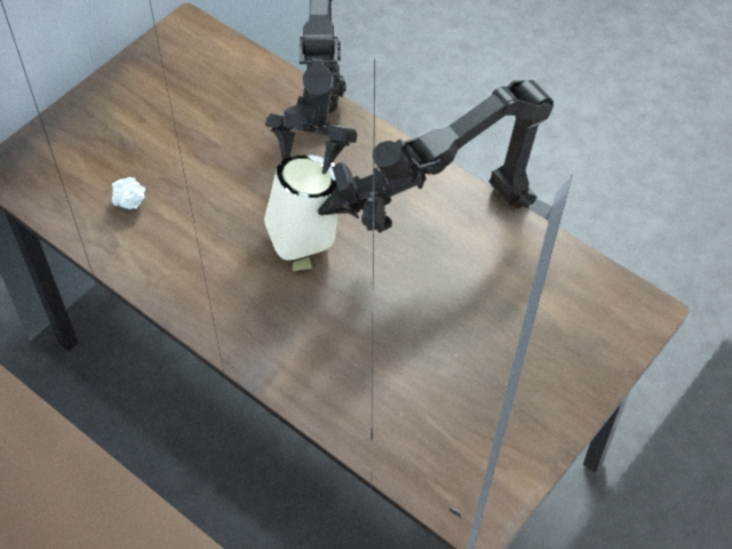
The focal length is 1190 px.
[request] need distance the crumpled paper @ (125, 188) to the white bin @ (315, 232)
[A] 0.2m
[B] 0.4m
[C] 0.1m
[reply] [B] 0.4m
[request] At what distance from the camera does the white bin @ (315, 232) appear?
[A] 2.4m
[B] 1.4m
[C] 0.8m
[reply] [A] 2.4m
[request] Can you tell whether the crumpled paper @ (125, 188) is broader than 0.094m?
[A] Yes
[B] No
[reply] [B] No
